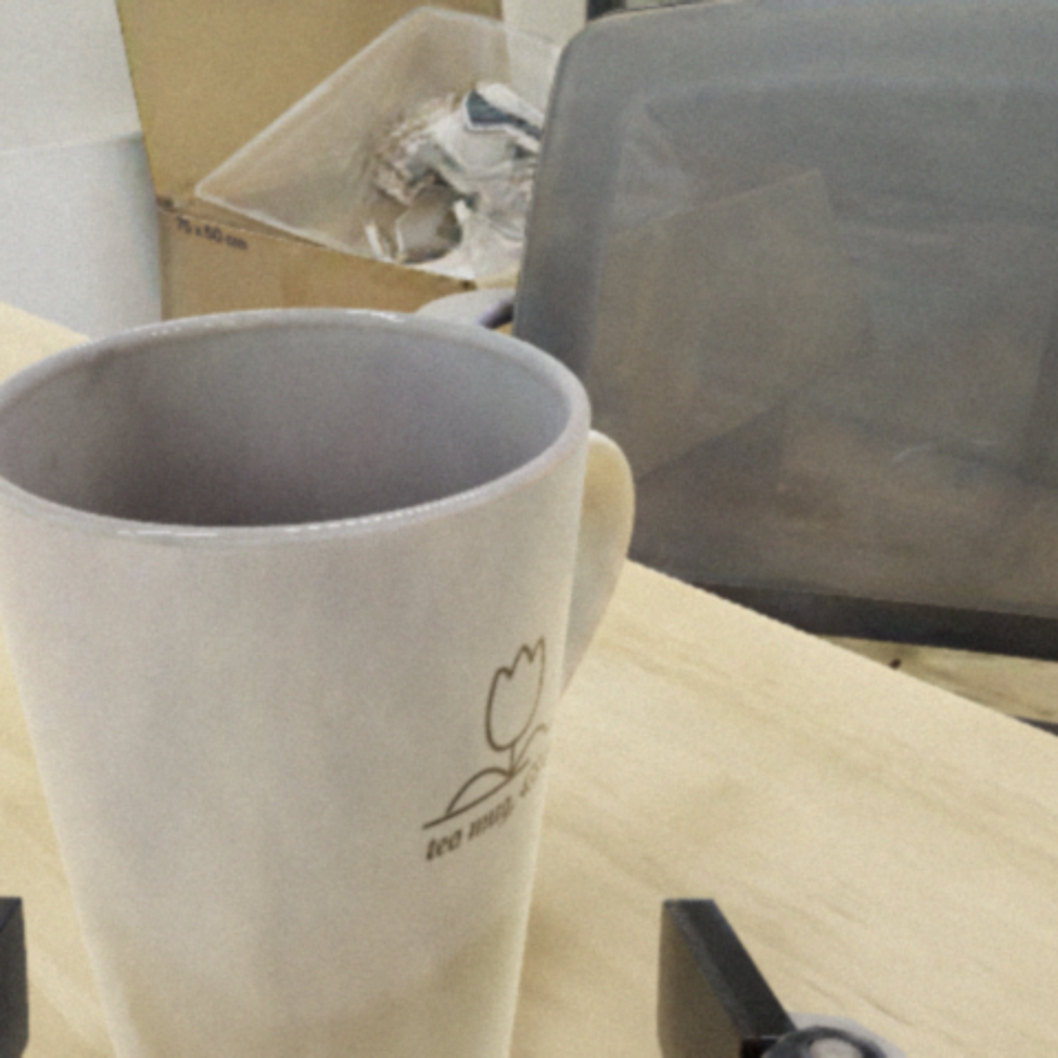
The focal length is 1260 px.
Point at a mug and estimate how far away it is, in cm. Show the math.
Position in the image: (309, 825)
Edges: (17, 683), (568, 683)
Size in pixels = 568 - 17 = 551 px
Physical size ~ 7.4 cm
Distance = focal length * physical size / size in pixels = 1260 * 7.4 / 551 = 16.9 cm
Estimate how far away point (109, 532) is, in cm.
13.9
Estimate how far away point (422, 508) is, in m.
0.140
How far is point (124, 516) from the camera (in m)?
0.206
